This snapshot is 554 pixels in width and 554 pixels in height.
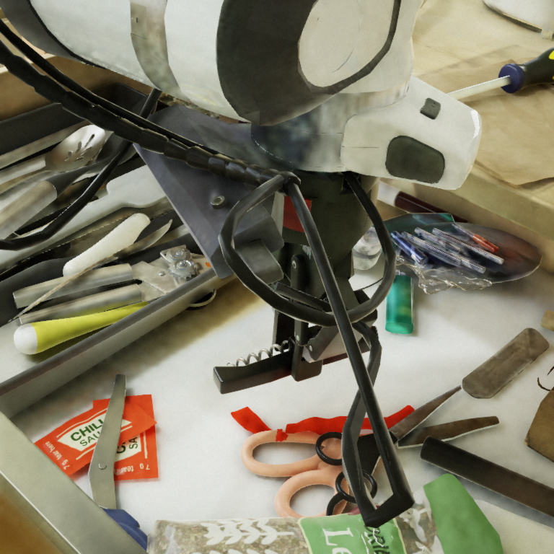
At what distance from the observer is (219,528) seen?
17.65 inches

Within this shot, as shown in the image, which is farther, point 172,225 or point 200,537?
point 172,225

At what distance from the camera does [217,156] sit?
1.275 ft

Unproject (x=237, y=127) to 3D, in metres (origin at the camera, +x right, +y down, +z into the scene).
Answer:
(-0.023, -0.088, 0.449)

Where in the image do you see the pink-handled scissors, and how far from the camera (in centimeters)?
[305, 472], 52.9 centimeters

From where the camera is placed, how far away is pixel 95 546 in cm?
31.4

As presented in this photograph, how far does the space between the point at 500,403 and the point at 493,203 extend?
0.596 feet

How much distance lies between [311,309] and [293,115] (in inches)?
3.76

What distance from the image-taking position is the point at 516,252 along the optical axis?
72.9 cm

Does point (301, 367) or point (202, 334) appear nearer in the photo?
point (301, 367)

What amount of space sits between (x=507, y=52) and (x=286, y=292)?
17.03 inches

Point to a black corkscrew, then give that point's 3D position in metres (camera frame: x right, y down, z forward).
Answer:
(224, 384), at (-0.036, 0.074, 0.529)

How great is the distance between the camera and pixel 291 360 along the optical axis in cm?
54.6

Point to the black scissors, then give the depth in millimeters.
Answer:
(419, 412), 577 millimeters

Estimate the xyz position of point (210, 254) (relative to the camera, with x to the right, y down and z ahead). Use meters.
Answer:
(-0.032, -0.011, 0.368)

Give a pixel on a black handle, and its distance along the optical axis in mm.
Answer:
[531,499], 518 mm

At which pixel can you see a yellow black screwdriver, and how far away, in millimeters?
(542, 67), 600 millimeters

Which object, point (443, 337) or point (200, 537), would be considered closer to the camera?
point (200, 537)

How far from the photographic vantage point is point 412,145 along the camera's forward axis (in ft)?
1.308

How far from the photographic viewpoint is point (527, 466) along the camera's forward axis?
21.93 inches

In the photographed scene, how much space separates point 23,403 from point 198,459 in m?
0.136

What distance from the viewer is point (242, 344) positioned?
63.9cm
